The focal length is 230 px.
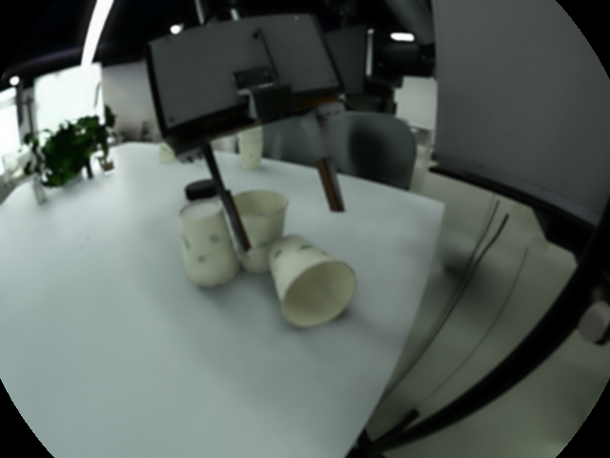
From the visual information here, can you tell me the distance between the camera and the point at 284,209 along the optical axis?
253mm

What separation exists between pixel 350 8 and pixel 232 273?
3.143ft

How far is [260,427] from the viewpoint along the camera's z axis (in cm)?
12.5

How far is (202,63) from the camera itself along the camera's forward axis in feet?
0.401

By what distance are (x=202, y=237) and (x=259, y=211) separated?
0.093 meters

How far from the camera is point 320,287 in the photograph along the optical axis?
0.250 meters

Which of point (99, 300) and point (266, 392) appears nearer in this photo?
point (266, 392)

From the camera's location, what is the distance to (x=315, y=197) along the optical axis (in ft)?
1.600

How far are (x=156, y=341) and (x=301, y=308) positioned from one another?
0.502ft

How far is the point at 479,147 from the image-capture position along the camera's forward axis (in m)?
0.158

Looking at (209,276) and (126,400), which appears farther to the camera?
(209,276)

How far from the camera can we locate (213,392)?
0.146m

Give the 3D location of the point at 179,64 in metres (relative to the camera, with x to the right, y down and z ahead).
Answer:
(-0.086, -0.113, 0.117)

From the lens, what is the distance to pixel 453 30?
111 mm

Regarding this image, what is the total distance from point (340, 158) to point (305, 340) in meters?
0.565

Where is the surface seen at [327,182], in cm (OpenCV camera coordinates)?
(1.8, -3.7, 18.5)

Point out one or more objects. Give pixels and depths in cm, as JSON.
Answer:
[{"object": "green potted plant", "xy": [63, 151], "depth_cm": 45.6}, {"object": "paper cup", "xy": [297, 273], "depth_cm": 18.5}]

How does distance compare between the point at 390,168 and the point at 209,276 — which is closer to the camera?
the point at 209,276
